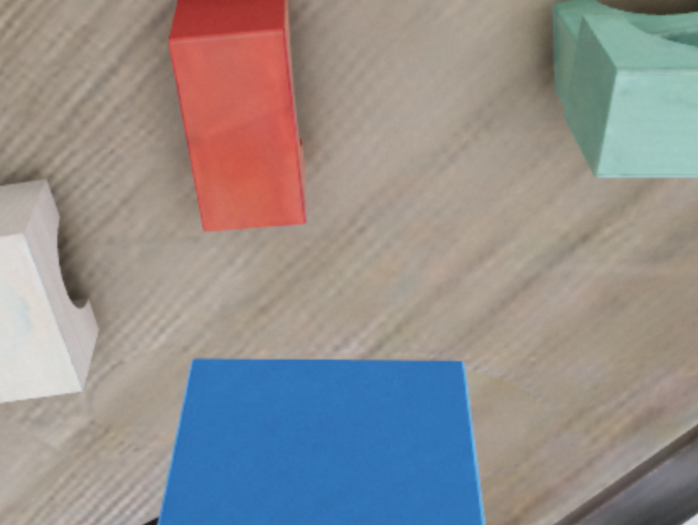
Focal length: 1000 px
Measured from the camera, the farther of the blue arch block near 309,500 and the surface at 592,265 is the surface at 592,265.
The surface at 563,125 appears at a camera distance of 300 mm.
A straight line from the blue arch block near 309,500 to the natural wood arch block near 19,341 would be 229 mm long.
